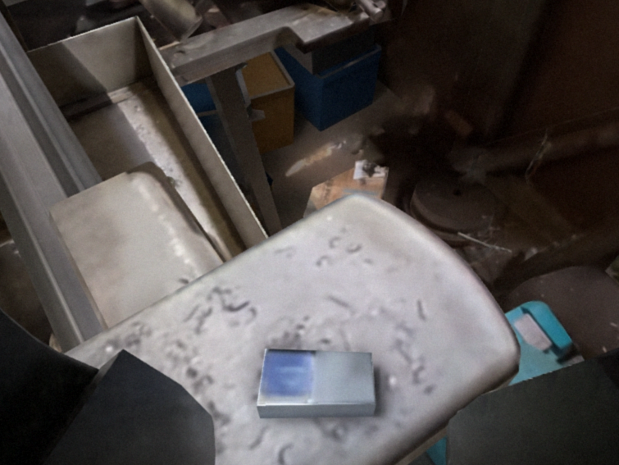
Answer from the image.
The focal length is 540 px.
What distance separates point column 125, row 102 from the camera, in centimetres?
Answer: Approximately 58.2 cm.
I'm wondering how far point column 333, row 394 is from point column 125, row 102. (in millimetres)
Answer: Straight line: 524 mm.
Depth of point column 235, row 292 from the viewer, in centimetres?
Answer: Approximately 16.6 cm.
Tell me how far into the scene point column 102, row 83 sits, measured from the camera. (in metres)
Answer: It's about 0.573 m away.
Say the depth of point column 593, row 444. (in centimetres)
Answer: Close to 5.0 cm.
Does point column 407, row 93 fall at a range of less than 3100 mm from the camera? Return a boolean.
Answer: true
